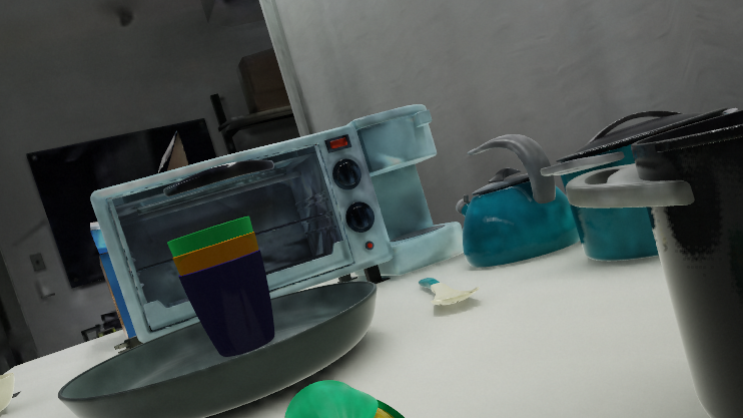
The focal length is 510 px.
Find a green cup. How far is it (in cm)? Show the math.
Pixel: (179, 250)
Endpoints: (170, 249), (251, 223)
Size in pixels = sqrt((251 - 170)^2 + (249 - 223)^2) = 85 px
Real size ≈ 7.4 cm
Depth = focal length * real size / size in pixels = 510 * 7.4 / 85 = 44.4 cm
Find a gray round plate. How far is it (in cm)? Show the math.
Pixel: (334, 324)
Endpoints: (73, 412), (374, 312)
Size in pixels = sqrt((374 - 73)^2 + (412 - 312)^2) = 317 px
Real size ≈ 20.2 cm
Depth = focal length * real size / size in pixels = 510 * 20.2 / 317 = 32.5 cm
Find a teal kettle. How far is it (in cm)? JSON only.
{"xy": [534, 225], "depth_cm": 49.6}
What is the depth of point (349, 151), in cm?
62.9
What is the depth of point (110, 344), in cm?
97.7
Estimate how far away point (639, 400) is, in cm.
18.3
